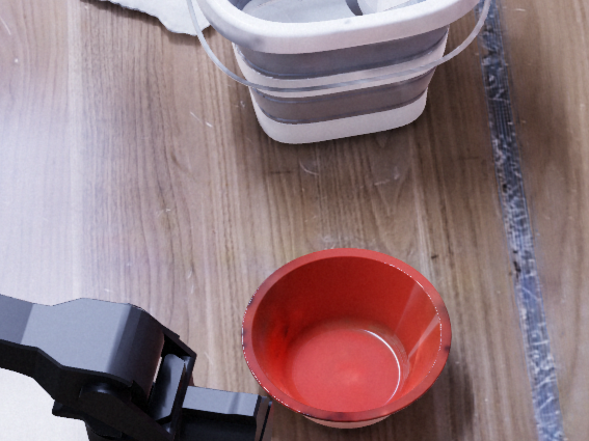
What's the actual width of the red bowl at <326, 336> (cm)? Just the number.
16
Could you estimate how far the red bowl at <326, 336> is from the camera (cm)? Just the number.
288
